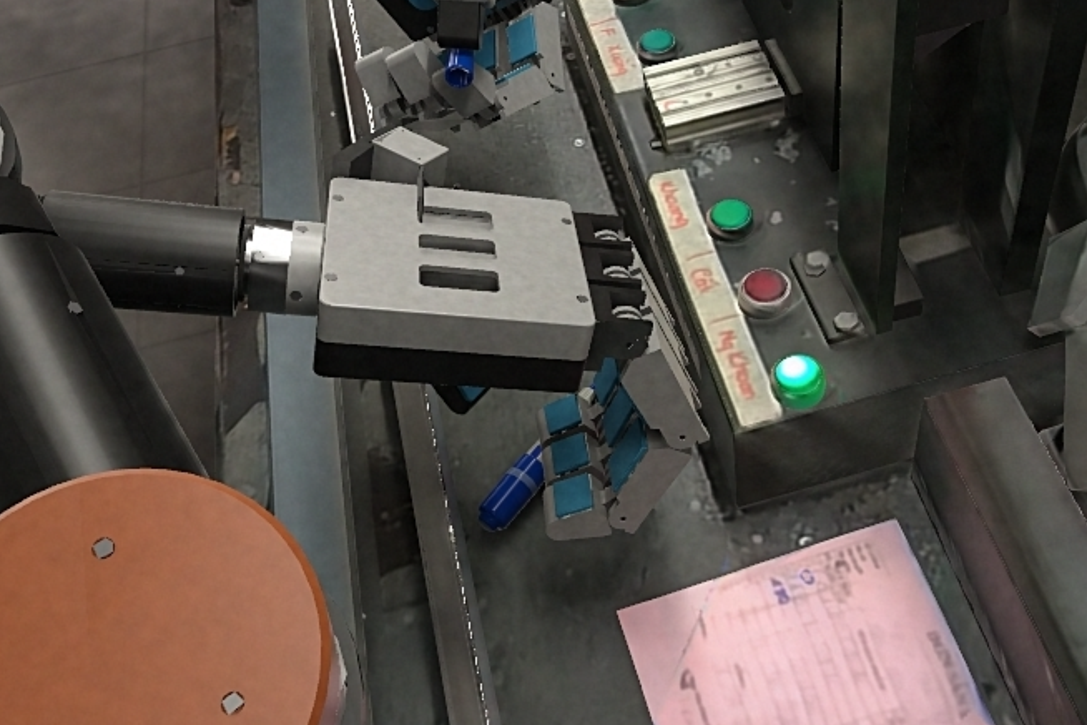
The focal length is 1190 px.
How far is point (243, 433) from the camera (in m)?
0.755
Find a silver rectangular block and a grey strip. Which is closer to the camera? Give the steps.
Silver rectangular block: at (715, 85), depth ≈ 75.9 cm
Grey strip: at (434, 498), depth ≈ 65.5 cm
Depths: 65.5 < 75.9
Answer: grey strip
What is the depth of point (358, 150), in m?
0.558
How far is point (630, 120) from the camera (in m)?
0.784
